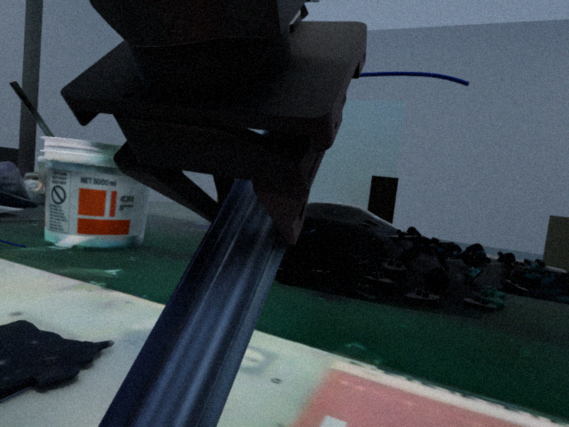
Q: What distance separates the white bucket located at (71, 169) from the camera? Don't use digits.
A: six hundred seventy-five millimetres
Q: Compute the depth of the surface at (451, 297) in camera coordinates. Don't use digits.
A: six hundred twenty millimetres
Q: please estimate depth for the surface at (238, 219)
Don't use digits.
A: one hundred eighty-six millimetres
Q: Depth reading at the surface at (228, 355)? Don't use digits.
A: one hundred sixty-three millimetres
